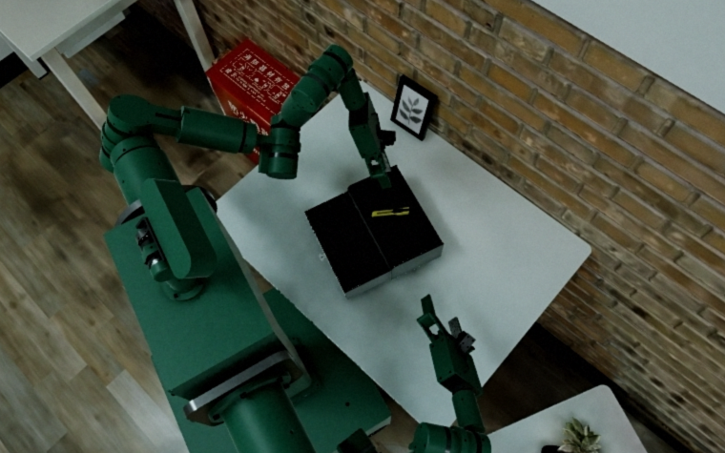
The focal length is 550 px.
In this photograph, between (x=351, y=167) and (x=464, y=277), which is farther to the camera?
(x=351, y=167)

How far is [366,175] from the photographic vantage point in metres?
1.491

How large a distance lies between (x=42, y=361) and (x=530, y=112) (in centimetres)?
195.6

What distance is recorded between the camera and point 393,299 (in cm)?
134.3

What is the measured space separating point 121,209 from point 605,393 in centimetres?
195.3

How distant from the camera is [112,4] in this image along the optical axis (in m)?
1.796

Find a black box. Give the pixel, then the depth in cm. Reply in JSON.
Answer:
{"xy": [399, 249], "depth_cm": 132.1}

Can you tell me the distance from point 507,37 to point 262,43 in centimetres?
109.9

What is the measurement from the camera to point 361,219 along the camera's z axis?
4.678 ft

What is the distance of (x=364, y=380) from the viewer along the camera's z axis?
1.689 metres

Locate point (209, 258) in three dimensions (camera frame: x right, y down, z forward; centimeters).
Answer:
(-20.0, 4.2, 72.2)

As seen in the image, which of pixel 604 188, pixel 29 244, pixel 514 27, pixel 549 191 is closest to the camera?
pixel 514 27

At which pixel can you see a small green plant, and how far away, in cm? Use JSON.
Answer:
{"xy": [584, 440], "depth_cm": 144.3}

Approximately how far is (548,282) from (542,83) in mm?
493

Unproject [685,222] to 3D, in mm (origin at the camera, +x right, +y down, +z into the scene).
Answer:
(646, -8, 1104)

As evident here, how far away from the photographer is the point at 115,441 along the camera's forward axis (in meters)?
1.953

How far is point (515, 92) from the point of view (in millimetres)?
1190

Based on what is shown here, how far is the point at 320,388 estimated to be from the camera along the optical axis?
1.685 m

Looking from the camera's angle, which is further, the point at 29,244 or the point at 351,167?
the point at 29,244
